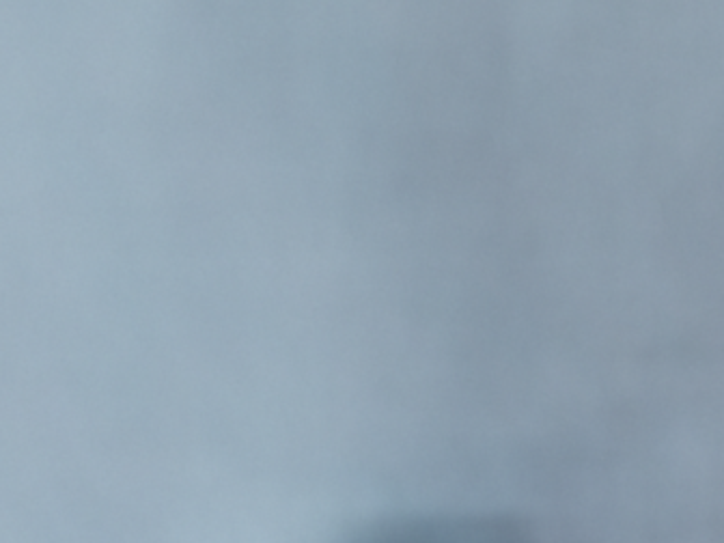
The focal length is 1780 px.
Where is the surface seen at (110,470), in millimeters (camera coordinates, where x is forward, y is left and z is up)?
(116, 16, -13)

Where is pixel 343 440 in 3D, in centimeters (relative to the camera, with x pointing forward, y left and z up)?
(11.3, 0.1, -1.1)

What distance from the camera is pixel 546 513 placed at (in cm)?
11.5

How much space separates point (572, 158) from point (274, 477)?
0.029 meters

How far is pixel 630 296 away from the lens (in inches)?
4.22

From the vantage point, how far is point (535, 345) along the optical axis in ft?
0.358

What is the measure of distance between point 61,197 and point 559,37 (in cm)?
3.1

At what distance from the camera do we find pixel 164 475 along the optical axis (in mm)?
115

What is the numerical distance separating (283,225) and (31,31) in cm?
1.8

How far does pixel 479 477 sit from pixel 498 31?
1.19 inches

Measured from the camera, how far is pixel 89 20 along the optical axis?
0.101m

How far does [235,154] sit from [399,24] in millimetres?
13

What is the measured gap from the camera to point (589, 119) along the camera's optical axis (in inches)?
4.01

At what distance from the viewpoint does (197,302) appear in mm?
109

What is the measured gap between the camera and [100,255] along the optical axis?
0.355 ft

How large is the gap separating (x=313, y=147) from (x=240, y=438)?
0.021m

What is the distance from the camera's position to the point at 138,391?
0.113 m

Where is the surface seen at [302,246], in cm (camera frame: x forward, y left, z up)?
(10.7, 0.3, 0.1)
